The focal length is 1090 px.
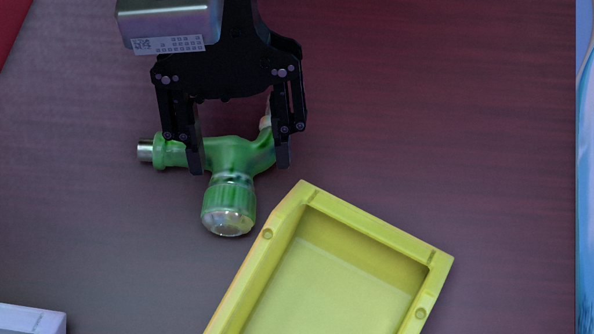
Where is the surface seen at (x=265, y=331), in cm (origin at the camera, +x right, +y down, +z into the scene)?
(-2.2, 11.6, 76.7)

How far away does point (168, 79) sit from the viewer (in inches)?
25.44

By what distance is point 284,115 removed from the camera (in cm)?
66.2

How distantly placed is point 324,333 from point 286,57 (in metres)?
0.224

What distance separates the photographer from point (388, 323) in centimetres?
76.9

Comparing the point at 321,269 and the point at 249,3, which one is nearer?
the point at 249,3

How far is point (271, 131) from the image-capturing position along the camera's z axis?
2.586 feet

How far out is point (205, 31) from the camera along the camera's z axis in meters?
0.497

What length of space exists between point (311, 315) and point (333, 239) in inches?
2.22

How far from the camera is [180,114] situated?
0.666 metres

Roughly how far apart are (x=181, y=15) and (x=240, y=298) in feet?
0.840

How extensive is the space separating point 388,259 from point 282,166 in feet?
0.442

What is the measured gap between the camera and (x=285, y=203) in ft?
2.387

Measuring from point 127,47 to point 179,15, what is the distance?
1.31 inches

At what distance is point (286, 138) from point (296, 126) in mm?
14

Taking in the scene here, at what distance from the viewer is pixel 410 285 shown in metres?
0.773

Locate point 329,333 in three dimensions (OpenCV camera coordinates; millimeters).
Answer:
(23, 117, 767)

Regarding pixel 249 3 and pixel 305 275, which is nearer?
pixel 249 3

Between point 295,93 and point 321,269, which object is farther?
point 321,269

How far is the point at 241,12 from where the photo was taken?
628 mm

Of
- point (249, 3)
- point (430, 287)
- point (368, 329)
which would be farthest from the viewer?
point (368, 329)

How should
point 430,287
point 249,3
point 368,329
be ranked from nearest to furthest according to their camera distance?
point 249,3 < point 430,287 < point 368,329

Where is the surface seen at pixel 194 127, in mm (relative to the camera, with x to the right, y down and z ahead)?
(-63, -24, 669)
